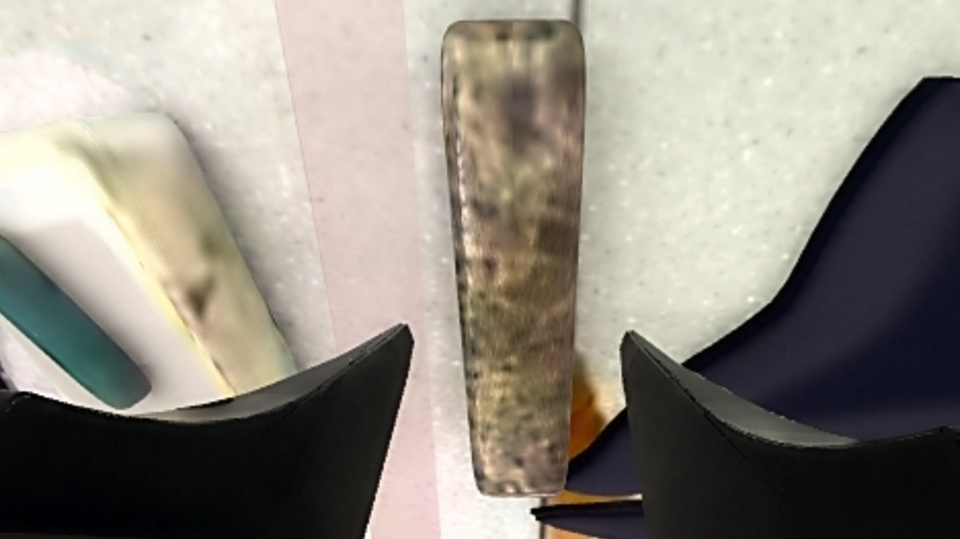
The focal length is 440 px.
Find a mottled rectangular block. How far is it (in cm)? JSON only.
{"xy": [495, 68], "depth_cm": 14.5}
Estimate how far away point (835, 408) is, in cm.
24.2
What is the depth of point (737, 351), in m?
0.228
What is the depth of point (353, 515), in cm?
11.5
